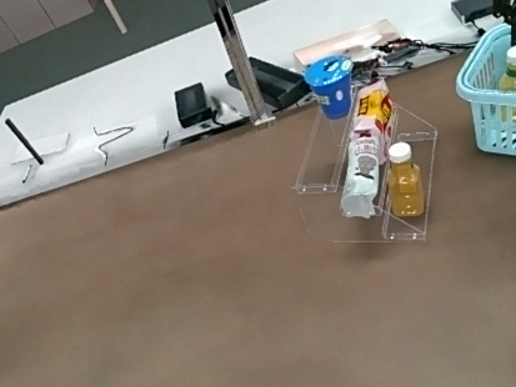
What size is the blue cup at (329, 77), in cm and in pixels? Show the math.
Actual size ≈ 12.9 cm
Edges: (329, 56), (329, 118)
Apparent size = 118 - 56 = 62 px
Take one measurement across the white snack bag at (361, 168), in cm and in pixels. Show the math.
Actual size ≈ 15.8 cm
Edges: (356, 215), (366, 137)
Apparent size = √((366 - 356)² + (215 - 137)²) = 79 px
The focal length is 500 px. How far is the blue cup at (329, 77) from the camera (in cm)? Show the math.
Depth = focal length · actual size / apparent size = 500 · 12.9 / 62 = 104.0 cm
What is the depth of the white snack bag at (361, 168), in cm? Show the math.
Depth = focal length · actual size / apparent size = 500 · 15.8 / 79 = 100.0 cm
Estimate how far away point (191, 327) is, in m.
1.10
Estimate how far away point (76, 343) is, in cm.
121.2
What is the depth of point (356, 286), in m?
1.01
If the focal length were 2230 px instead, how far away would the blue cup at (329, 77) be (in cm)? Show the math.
Depth = focal length · actual size / apparent size = 2230 · 12.9 / 62 = 464.0 cm
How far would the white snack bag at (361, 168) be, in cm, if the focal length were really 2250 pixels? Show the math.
Depth = focal length · actual size / apparent size = 2250 · 15.8 / 79 = 450.0 cm
